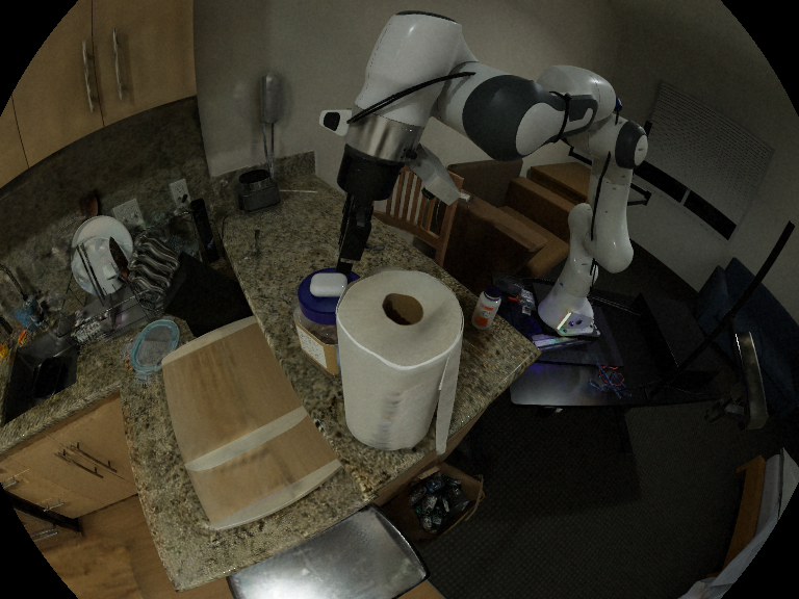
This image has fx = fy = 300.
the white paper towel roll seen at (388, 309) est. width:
13.2 cm
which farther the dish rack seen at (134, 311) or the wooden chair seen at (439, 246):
The wooden chair
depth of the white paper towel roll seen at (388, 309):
34.9 cm
